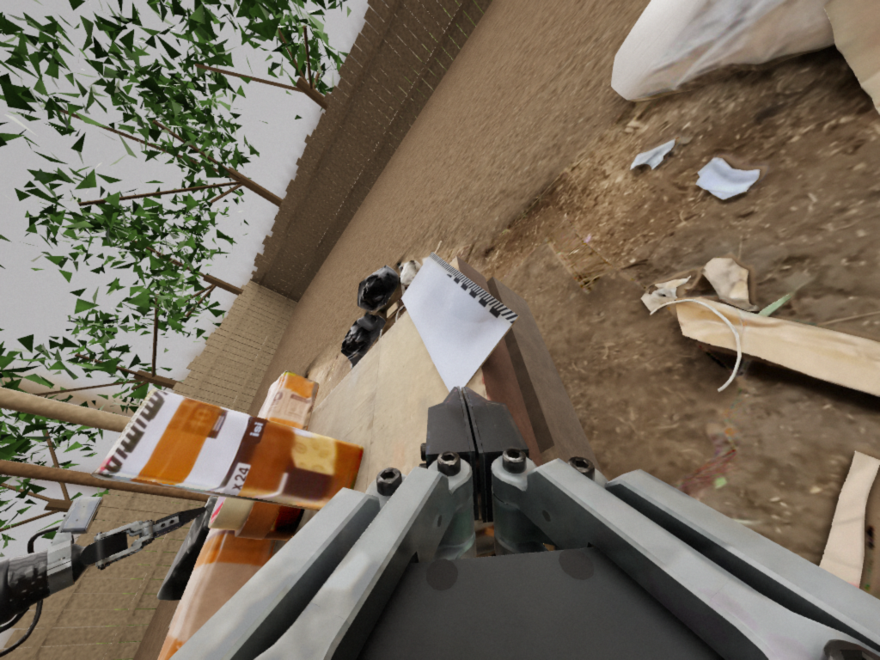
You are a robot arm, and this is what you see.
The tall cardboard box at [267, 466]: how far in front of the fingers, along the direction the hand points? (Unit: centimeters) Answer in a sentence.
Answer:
Along the gripper's pointing direction, the tall cardboard box at [267, 466] lies ahead of the fingertips by 23.0 cm.
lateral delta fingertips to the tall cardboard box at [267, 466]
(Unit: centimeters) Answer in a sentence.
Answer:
The lateral offset of the tall cardboard box at [267, 466] from the gripper fingertips is 23.6 cm left.
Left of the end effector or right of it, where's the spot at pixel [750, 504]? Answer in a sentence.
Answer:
The spot at pixel [750, 504] lies to the gripper's right.
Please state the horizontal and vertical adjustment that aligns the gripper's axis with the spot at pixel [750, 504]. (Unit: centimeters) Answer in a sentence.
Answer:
The alignment correction needed for the spot at pixel [750, 504] in the gripper's frame is 33.3 cm right and 19.8 cm down.
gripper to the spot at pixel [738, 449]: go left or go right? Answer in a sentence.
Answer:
The lateral correction needed for the spot at pixel [738, 449] is to the right.
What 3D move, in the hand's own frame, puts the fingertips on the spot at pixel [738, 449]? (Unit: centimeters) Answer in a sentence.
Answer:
Using the gripper's own axes, the move from the fingertips to the spot at pixel [738, 449] is 35.4 cm right, 16.0 cm down and 19.5 cm forward.
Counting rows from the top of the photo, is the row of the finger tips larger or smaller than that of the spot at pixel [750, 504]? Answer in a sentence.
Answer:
The row number is smaller for the finger tips.
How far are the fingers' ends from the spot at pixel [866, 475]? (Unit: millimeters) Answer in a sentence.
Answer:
The straight-line distance between the gripper tips and the spot at pixel [866, 475] is 433 mm.
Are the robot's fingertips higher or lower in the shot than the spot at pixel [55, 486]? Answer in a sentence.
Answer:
The robot's fingertips are higher in the shot.
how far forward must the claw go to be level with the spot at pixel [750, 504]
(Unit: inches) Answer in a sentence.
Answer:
Only counting the approach direction, the spot at pixel [750, 504] is forward of the fingertip plane by 6.0 in.
